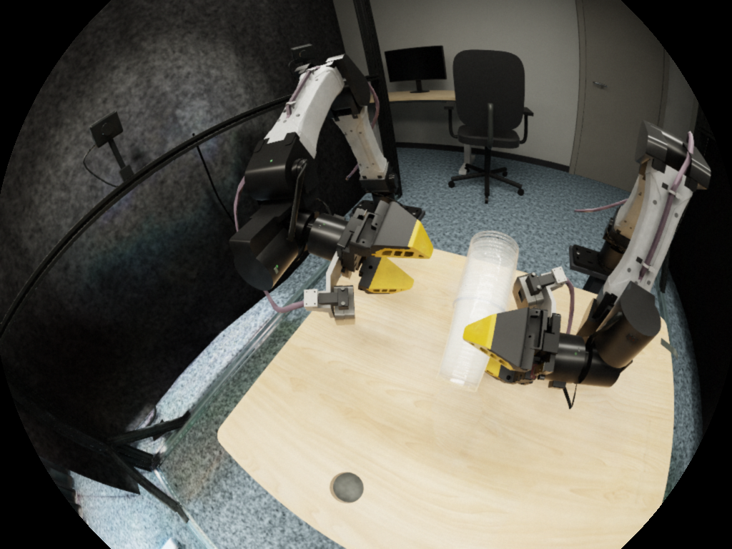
Roughly how far is point x=403, y=540 from point x=427, y=312 in the actual scene?
392 millimeters
Roughly how far is point x=319, y=58 from point x=185, y=62 in the actual scene?
897 millimeters
Roughly how far is point x=500, y=77 from point x=201, y=470 in the actual scene?
2614 millimeters
Depth of point x=591, y=377 from the viewer?
189 millimeters
Which of point x=500, y=77 and point x=427, y=312 is at the greater distance from the camera?
point x=500, y=77
Pick the nearer of point x=403, y=540 and point x=319, y=58.
point x=403, y=540
For this photo, is point x=201, y=470 or point x=185, y=62 closer to the camera?
point x=185, y=62
